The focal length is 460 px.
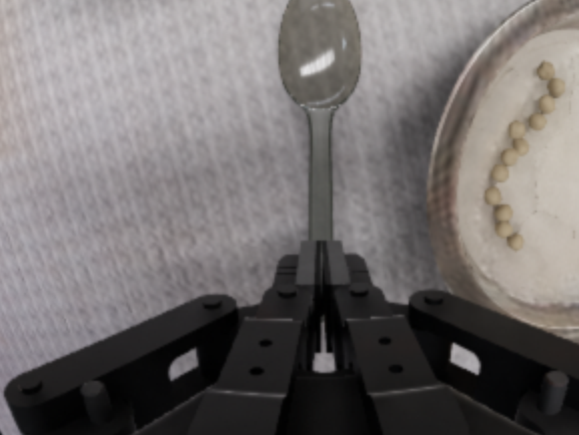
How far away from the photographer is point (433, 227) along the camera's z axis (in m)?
0.138

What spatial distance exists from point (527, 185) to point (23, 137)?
20.5 cm

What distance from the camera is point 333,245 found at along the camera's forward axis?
147mm

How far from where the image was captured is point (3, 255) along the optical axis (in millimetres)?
195

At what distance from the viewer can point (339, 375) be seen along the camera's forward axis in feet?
0.277

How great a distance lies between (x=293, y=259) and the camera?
14.8 centimetres

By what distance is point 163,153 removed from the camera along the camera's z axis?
6.90 inches

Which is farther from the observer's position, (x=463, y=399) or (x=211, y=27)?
(x=211, y=27)

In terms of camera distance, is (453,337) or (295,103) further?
(295,103)

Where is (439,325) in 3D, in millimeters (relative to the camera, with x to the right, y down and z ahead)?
(34, 25, 98)

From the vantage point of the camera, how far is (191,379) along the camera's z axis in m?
0.111

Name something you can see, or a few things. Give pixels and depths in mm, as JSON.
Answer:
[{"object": "smoky clear spoon", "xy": [321, 75], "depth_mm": 161}]

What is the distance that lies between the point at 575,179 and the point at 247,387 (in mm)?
143

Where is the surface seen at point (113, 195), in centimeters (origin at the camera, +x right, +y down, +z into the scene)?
(-7.3, -0.8, 18.2)

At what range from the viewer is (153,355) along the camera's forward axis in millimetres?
91

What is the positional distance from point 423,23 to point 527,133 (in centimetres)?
5.6

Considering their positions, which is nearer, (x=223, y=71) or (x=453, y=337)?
(x=453, y=337)

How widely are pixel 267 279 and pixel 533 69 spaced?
0.131m
